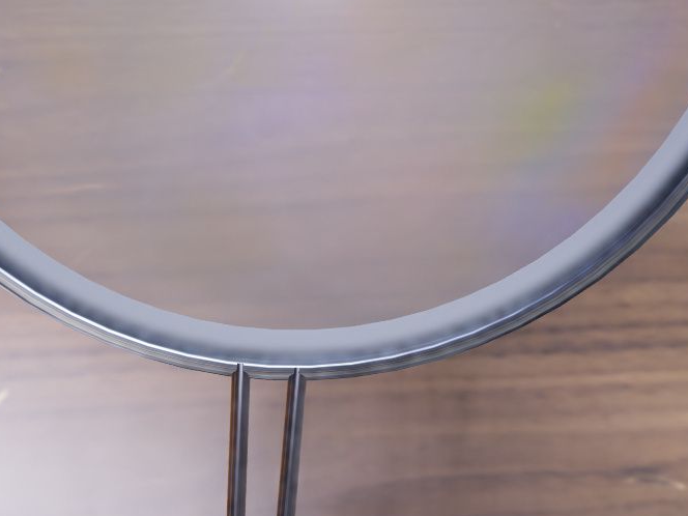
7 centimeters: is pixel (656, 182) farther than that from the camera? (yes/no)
Yes
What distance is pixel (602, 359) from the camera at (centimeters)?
23.7
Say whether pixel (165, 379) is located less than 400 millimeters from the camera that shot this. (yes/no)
Yes
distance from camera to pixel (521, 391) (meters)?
0.234
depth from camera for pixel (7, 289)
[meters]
0.140
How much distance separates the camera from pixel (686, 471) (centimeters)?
23.5
